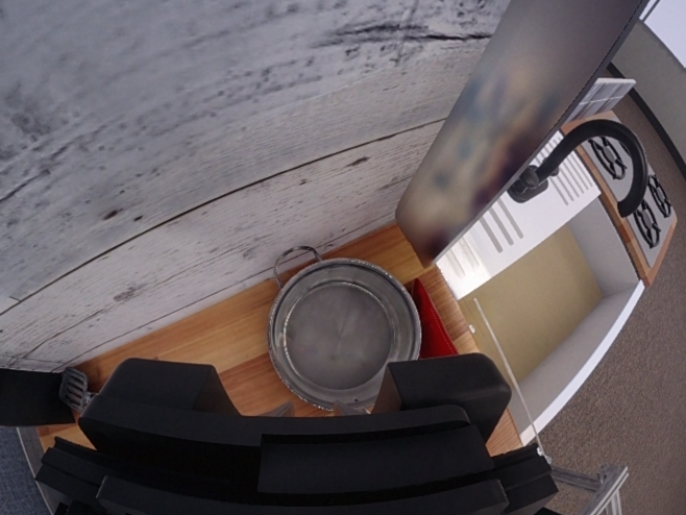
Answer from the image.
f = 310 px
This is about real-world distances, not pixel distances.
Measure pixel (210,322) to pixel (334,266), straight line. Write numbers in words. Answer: ten centimetres
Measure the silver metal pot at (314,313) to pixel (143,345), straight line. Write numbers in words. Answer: thirteen centimetres
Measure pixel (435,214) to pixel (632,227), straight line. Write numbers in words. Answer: thirty-nine centimetres
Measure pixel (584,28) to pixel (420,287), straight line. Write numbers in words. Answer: nineteen centimetres
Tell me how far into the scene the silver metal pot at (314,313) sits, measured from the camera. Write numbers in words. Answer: twenty-two centimetres
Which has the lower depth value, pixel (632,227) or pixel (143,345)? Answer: pixel (143,345)
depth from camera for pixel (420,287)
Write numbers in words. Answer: twenty-two centimetres
